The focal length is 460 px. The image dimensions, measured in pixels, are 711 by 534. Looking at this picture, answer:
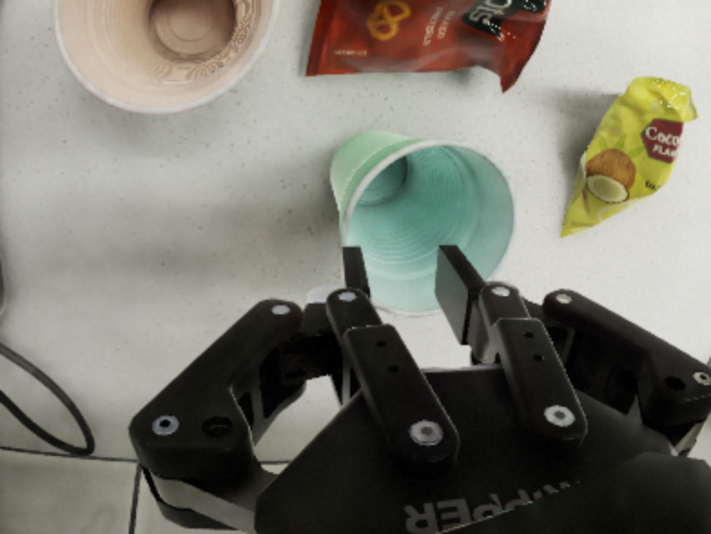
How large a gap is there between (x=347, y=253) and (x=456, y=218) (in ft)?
0.428

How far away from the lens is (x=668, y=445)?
0.074 m

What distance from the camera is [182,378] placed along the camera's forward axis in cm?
9.0

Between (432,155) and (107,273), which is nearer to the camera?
(432,155)

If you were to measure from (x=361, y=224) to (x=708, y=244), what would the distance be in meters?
0.455

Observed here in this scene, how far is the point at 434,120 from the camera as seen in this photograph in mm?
315

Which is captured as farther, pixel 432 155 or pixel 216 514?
pixel 432 155

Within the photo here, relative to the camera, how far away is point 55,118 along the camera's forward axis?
0.249 metres

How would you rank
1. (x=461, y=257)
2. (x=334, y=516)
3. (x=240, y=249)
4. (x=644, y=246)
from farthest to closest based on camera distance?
(x=644, y=246)
(x=240, y=249)
(x=461, y=257)
(x=334, y=516)

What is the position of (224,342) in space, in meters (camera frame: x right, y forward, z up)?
(-0.030, 0.103, -0.017)

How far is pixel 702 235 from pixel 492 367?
518 millimetres

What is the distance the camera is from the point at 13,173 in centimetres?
25.5

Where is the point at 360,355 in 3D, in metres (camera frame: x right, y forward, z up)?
(0.001, 0.095, -0.018)

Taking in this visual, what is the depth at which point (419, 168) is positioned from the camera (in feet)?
1.012

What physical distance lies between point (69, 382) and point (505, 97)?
0.421m

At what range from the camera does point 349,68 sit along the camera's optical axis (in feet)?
0.917

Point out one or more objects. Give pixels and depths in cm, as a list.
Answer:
- red snack bag [447,13]: 23.6 cm
- yellow snack bag [623,137]: 30.5 cm

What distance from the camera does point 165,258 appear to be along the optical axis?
0.313 meters
